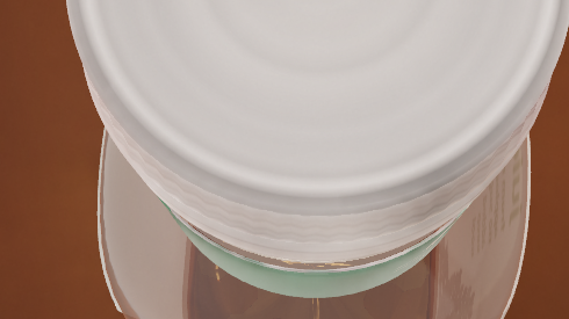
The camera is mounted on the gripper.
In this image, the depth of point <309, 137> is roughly 7.5 cm.
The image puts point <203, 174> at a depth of 7.4 cm.
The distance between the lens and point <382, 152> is 7.4 cm.
